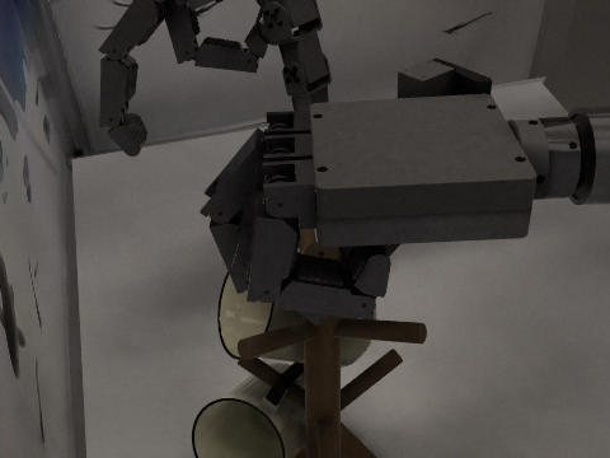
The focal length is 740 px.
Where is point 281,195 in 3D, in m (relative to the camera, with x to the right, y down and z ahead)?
(-0.011, -0.016, 0.352)

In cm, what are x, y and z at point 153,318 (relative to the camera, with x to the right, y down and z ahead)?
(-16.9, 10.0, 82.3)

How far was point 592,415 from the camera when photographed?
72.9cm

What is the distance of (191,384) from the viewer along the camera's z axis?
2.494ft

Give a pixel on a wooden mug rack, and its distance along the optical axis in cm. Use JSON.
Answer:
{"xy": [328, 428], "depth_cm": 55.5}

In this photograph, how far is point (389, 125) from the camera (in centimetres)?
39.4

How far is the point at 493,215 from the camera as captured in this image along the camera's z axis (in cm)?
35.4

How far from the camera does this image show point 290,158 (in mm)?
374

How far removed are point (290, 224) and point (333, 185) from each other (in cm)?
3.3

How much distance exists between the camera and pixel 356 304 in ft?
1.284

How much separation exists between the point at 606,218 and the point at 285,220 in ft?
2.219

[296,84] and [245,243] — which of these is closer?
[245,243]

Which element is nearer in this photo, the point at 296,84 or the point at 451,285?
the point at 296,84

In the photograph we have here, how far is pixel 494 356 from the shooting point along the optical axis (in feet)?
2.557

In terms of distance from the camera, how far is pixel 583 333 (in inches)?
31.45

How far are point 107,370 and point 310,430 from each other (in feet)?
0.930

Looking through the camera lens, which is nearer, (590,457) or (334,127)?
(334,127)

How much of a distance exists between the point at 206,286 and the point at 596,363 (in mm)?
424
